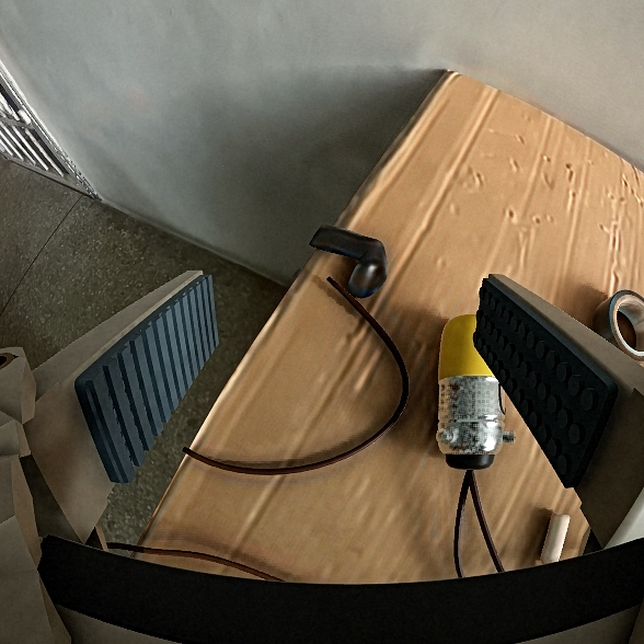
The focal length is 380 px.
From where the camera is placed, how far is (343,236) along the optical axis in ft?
0.64

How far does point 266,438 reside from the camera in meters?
0.17

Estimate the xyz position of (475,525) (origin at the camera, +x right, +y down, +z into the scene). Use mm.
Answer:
(70, 93, 148)

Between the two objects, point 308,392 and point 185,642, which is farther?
point 308,392

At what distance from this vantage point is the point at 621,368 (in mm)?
43

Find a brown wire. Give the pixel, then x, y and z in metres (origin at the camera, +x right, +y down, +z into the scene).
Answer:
[492,551], at (0.070, 0.095, 0.127)

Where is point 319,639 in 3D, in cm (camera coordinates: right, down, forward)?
(0.0, 1.7, 1.6)

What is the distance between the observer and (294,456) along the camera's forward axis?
163 millimetres

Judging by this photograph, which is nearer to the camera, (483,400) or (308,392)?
(483,400)

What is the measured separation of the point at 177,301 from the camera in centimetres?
7.3

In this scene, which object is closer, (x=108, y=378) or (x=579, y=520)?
(x=108, y=378)

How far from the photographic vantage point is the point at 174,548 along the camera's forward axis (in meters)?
0.15

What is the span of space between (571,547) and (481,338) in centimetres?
14.6

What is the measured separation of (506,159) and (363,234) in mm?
119

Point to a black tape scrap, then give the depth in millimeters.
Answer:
(375, 277), 180 millimeters

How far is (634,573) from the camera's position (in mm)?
15

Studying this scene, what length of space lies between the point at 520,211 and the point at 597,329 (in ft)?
0.27

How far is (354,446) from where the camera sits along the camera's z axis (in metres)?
0.16

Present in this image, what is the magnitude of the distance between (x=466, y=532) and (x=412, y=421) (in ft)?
0.20
